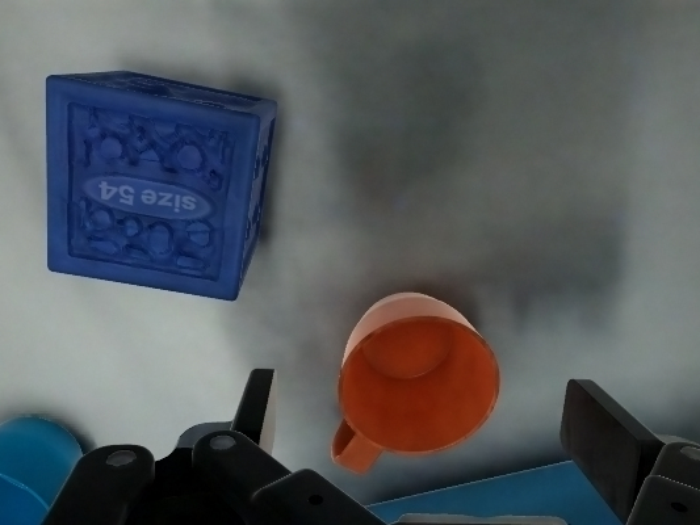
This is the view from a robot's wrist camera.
Which is closer to the camera if you compare point (138, 352) and point (260, 460)?
A. point (138, 352)
B. point (260, 460)
B.
The blue building block at (198, 154) and the orange mug at (445, 390): which one is nearer to the camera?
A. the orange mug
B. the blue building block
B.
How far is point (62, 310) from me, looking through this camera?
A. 35 mm
B. 64 mm
C. 211 mm
D. 116 mm
C.
Point (481, 58) — depth?
A. 85 mm
B. 183 mm
C. 125 mm
B.
If I'm looking through this camera, how far away is point (455, 25)?
A. 43 mm
B. 179 mm
C. 88 mm
D. 364 mm
B.
What's the z-distance of point (590, 280) from the camera?
A. 133 mm
B. 214 mm
B.
Range to point (279, 148)?
A. 95 mm
B. 775 mm
C. 192 mm
D. 385 mm
C.
If I drew a straight line from the blue building block at (198, 154) to point (62, 310), how long would it be?
A. 113 mm
B. 238 mm
A.
